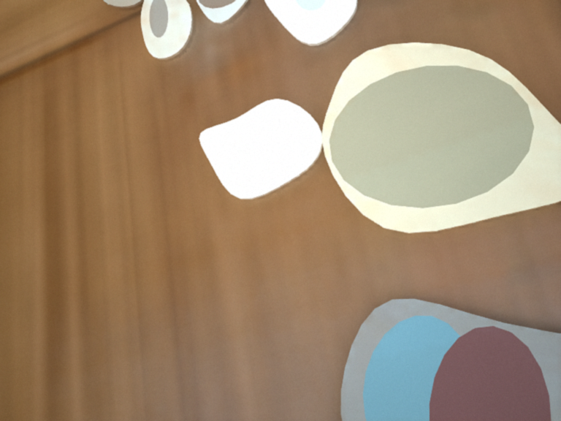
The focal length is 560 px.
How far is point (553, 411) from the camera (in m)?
0.12
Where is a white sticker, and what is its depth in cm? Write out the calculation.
Location: (254, 165)
Endpoints: (215, 172), (316, 121)
Apparent size = √((316 - 215)² + (172 - 121)²) = 113 px
Real size ≈ 3.3 cm
Depth = focal length · real size / apparent size = 560 · 3.3 / 113 = 16.4 cm
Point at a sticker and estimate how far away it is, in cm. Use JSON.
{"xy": [445, 107], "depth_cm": 14.5}
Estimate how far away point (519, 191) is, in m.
0.13
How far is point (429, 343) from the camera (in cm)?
13.0
